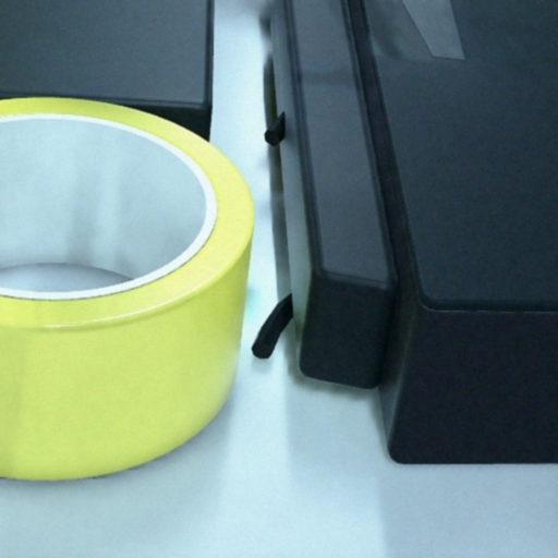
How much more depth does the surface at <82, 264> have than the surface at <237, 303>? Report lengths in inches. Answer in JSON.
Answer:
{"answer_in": 2.4}
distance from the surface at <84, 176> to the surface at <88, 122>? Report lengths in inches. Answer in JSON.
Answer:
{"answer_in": 0.7}
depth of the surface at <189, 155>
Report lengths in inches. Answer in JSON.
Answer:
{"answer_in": 14.3}
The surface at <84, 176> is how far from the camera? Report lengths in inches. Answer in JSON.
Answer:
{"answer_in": 15.0}
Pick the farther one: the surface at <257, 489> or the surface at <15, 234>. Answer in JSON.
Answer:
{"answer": "surface at <15, 234>"}
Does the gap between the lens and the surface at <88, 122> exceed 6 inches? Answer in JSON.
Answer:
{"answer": true}
